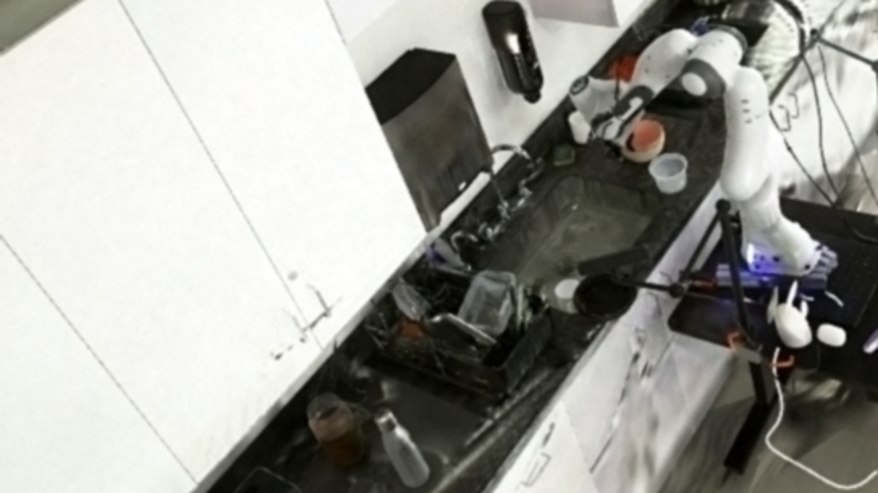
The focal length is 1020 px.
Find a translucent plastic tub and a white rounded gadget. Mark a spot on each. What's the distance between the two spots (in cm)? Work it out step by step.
Translucent plastic tub: at (665, 165), depth: about 319.7 cm
White rounded gadget: at (791, 330), depth: about 268.6 cm
Offset in the image plane: about 51.1 cm
Depth offset = 319.7 - 268.6 = 51.1 cm
Total distance = sqrt(offset in the image plane^2 + depth offset^2) = sqrt(51.1^2 + 51.1^2) = 72.3 cm
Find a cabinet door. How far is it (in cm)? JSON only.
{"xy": [615, 430], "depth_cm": 300.6}
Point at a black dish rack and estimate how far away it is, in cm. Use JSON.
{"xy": [417, 358], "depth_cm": 287.4}
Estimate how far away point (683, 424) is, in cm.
338.4
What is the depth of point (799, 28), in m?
3.63
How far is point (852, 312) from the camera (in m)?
2.75
